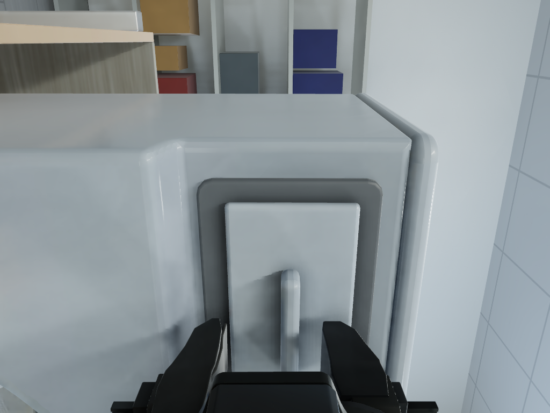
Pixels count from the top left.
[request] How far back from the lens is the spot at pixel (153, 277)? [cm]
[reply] The spot at pixel (153, 277) sits about 15.7cm away.
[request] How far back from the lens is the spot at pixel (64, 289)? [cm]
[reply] The spot at pixel (64, 289) sits about 15.9cm away.
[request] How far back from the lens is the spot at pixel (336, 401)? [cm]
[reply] The spot at pixel (336, 401) sits about 9.5cm away.
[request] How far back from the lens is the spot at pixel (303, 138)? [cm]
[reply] The spot at pixel (303, 138) sits about 15.9cm away.
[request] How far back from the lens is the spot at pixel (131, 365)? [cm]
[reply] The spot at pixel (131, 365) sits about 17.1cm away.
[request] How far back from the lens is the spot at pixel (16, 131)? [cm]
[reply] The spot at pixel (16, 131) sits about 17.0cm away.
